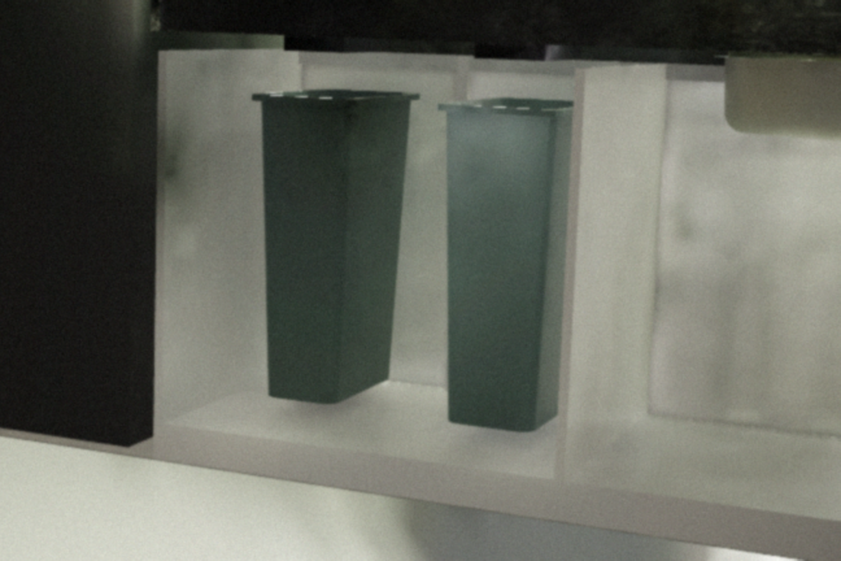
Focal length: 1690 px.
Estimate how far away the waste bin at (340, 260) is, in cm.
334.8
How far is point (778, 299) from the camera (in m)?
3.326
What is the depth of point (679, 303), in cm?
340.8
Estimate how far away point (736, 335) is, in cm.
336.9
